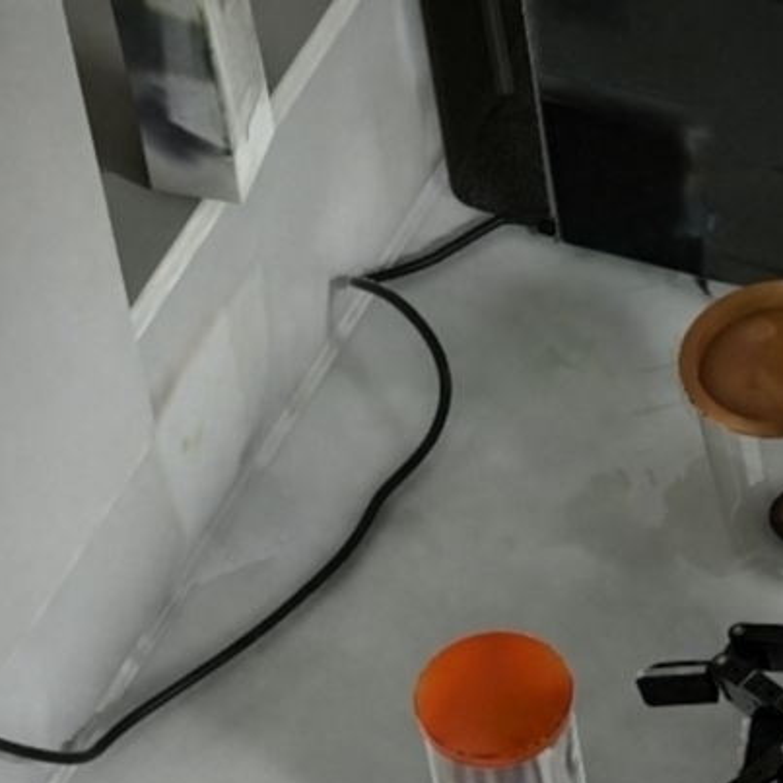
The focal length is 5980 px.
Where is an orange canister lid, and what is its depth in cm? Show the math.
Pixel: (513, 675)
Endpoints: (414, 699), (573, 699)
Apparent size = 573 - 414 = 159 px
True size ~ 7.6 cm
Distance = focal length * true size / apparent size = 5980 * 7.6 / 159 = 285.8 cm
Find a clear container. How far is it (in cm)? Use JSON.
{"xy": [774, 515], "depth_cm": 300.5}
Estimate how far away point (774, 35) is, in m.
2.998
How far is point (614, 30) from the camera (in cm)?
304.3
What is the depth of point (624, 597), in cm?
305.8
